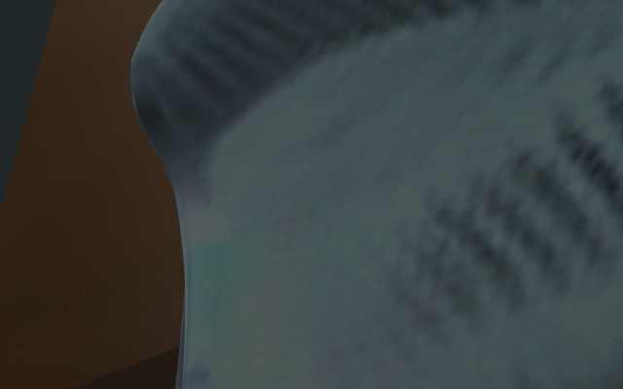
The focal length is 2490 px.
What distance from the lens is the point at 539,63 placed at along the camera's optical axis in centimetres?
55.0

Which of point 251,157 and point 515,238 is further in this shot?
point 251,157

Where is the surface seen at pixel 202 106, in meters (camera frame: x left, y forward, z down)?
(0.027, 0.611, -0.022)

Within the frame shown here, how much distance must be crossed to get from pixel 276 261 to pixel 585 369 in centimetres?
9.3

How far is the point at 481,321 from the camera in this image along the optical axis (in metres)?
0.527

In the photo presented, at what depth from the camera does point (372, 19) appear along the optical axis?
0.590 metres

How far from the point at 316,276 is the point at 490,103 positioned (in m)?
0.055

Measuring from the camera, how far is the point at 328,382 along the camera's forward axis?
540 mm

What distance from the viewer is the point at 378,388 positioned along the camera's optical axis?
533mm

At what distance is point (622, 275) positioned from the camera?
0.508 meters

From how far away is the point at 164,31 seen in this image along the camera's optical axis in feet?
2.042

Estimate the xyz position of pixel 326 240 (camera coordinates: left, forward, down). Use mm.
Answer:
(-3, 566, 11)

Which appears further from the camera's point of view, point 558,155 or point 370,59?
point 370,59

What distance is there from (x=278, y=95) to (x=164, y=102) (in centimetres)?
3.3

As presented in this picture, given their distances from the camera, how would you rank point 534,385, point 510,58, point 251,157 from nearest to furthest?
point 534,385 → point 510,58 → point 251,157

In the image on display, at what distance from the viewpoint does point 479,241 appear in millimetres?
538

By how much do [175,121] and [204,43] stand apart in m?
0.021

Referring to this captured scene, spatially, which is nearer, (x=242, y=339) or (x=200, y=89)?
(x=242, y=339)

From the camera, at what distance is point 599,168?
52.4cm

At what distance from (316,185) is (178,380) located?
5.9 cm

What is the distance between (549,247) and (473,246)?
2.1 cm

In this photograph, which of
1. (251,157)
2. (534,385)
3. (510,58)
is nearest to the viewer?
(534,385)

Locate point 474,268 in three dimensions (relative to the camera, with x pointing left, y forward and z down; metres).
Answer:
(-0.035, 0.535, 0.016)
